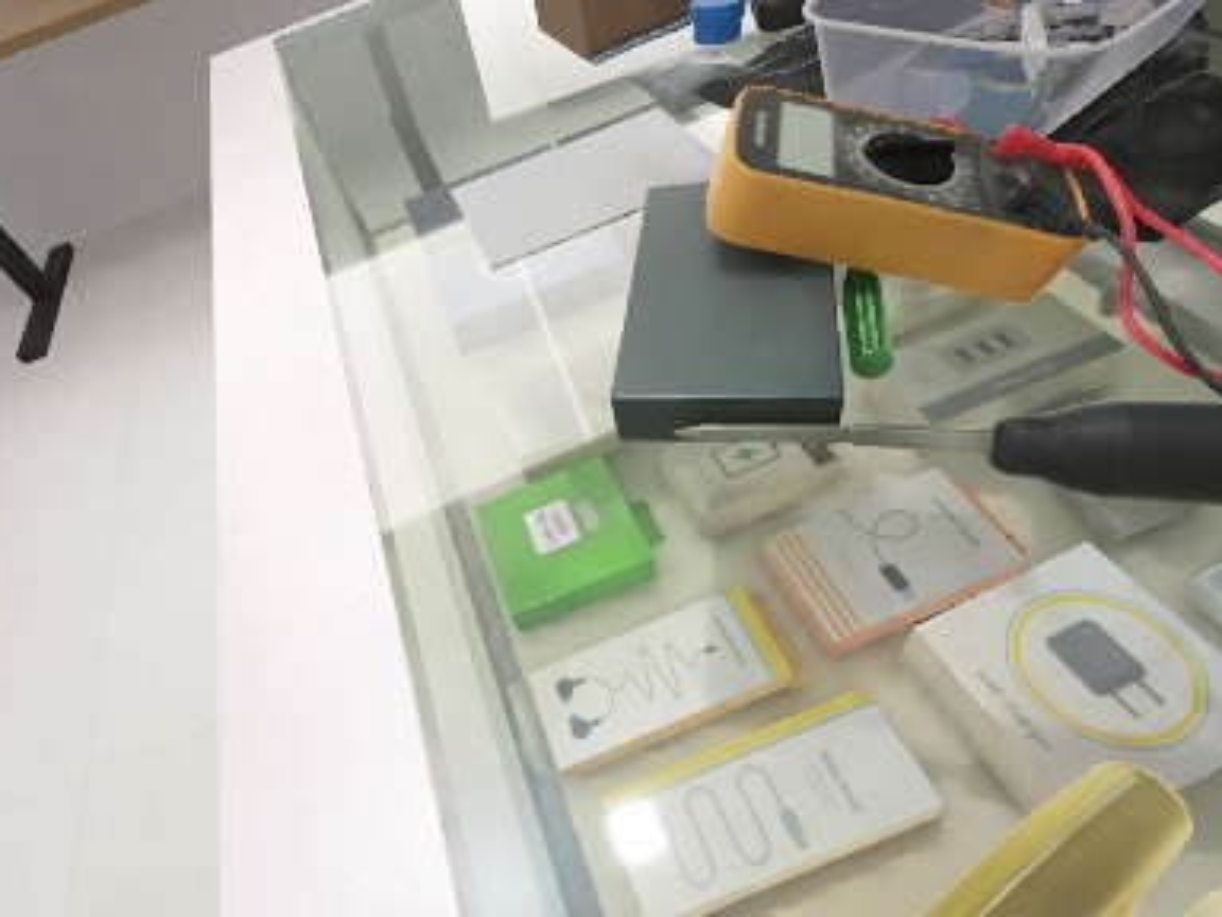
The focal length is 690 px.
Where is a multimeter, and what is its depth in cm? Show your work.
Location: (873, 192)
Edges: (719, 150), (1104, 233)
Size in the image = √((1104 - 719)² + (233 - 150)²) = 394 px
True size ≈ 14.1 cm
Depth = focal length · true size / size in the image = 690 · 14.1 / 394 = 24.7 cm
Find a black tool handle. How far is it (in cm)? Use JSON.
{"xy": [1207, 456], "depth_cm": 19.9}
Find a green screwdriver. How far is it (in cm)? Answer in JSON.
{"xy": [857, 304], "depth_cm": 28.8}
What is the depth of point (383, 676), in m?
0.249
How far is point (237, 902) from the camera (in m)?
0.213
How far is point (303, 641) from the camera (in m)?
0.266
